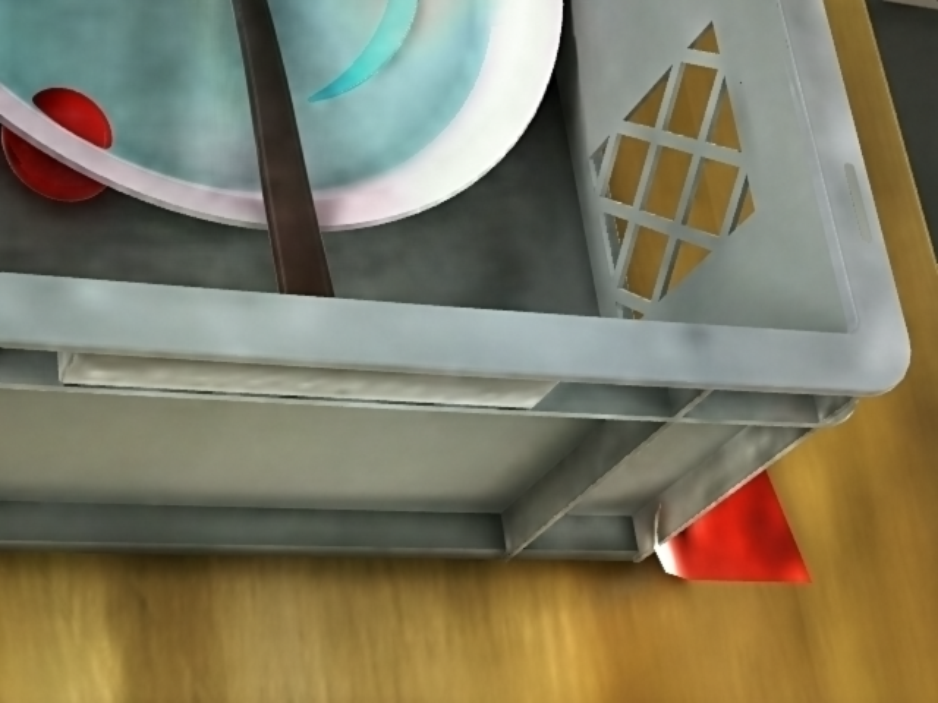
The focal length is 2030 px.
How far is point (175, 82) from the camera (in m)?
0.557
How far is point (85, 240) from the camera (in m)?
0.533
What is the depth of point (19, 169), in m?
0.527
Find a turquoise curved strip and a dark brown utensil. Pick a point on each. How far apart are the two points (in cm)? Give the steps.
Turquoise curved strip: pixel (406, 10), depth ≈ 60.7 cm
Dark brown utensil: pixel (292, 221), depth ≈ 52.7 cm
Gap across the image ≈ 7.4 cm
Depth gap = 60.7 − 52.7 = 8.0 cm
Distance = √(gap across the image² + depth gap²) = √(7.4² + 8.0²) = 10.9 cm
